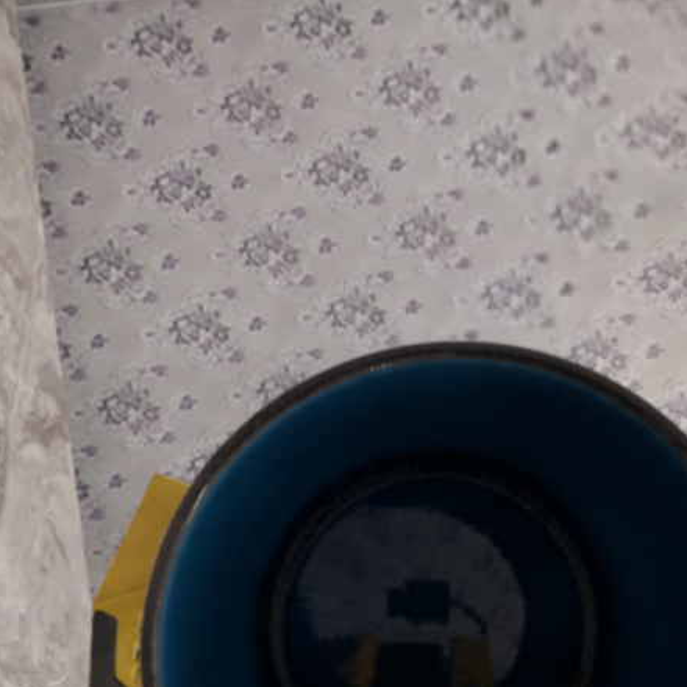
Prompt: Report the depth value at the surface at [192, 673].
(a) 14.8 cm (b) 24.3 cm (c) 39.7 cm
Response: a

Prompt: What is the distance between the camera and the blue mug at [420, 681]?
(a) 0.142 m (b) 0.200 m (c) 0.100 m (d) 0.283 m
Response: b

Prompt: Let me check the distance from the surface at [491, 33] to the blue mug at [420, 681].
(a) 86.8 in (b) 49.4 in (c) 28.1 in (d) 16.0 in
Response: c

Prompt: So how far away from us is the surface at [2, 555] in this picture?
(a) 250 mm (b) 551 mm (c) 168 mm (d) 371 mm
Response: b

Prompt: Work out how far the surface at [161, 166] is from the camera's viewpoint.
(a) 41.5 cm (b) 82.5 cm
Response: b

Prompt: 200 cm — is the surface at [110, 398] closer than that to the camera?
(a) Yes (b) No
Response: a

